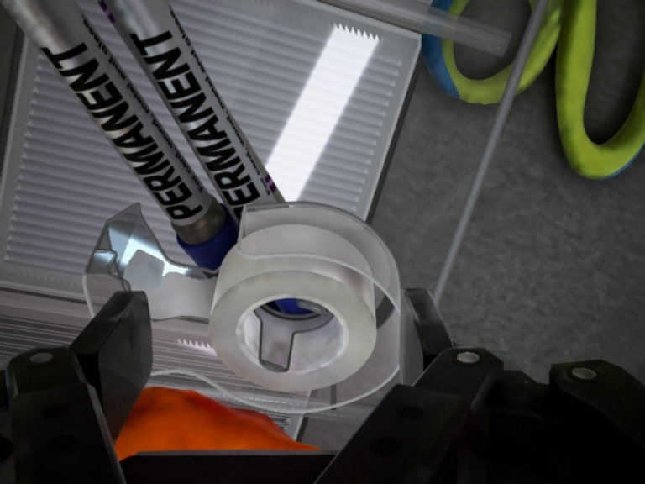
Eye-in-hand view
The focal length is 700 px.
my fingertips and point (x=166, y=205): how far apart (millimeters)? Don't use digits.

Forty-two millimetres.

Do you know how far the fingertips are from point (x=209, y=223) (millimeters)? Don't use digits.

Thirty-four millimetres.

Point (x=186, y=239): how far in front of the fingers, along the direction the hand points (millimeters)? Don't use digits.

Twenty-two millimetres.

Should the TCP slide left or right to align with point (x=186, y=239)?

Left.

